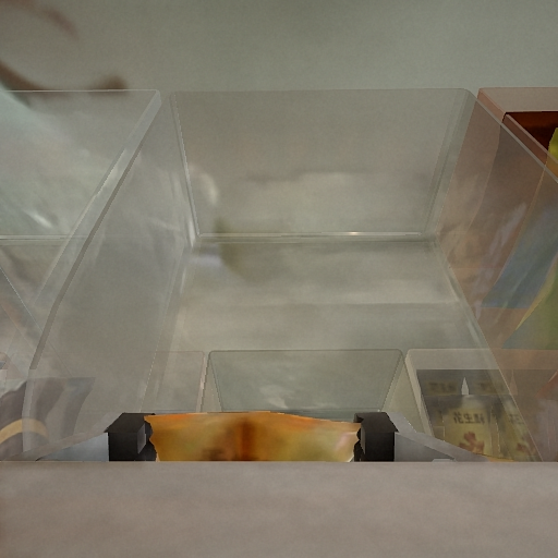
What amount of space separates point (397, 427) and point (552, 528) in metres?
0.06

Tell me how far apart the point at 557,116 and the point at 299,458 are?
0.997 feet

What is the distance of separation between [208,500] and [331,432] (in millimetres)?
65

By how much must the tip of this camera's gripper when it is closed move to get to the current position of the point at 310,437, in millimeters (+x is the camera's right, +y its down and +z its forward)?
(17, -1, -6)

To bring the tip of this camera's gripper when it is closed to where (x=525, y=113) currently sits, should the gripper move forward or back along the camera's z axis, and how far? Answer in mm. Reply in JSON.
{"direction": "forward", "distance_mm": 153}

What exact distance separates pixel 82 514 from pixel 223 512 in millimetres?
22

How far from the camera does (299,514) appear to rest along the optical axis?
63mm

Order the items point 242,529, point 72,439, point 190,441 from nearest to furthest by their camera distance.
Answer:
point 242,529
point 72,439
point 190,441

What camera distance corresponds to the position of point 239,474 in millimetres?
74

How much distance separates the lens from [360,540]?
58mm

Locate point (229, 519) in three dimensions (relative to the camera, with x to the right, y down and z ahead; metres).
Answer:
(-0.008, 0.037, 0.062)

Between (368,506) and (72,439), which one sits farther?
(72,439)

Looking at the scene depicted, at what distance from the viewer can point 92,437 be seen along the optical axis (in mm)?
108

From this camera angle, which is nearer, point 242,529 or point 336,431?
point 242,529

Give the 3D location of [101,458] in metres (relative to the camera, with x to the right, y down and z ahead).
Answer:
(-0.049, 0.049, 0.111)

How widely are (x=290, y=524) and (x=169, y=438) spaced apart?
77mm

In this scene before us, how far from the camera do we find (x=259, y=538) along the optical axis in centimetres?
5.8

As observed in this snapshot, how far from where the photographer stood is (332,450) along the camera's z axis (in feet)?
0.42

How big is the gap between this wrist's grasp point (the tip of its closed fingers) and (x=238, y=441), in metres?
0.007

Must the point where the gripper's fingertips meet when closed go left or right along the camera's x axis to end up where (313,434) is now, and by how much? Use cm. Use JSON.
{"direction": "right", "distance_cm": 1.8}

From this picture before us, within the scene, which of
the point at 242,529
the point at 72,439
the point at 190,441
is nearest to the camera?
the point at 242,529

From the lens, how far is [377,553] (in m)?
0.06

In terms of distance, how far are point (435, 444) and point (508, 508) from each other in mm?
40

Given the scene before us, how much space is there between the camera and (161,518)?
0.06m

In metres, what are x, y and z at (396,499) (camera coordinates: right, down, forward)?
(0.019, 0.037, 0.067)

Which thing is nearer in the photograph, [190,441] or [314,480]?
[314,480]

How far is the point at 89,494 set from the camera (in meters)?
0.07
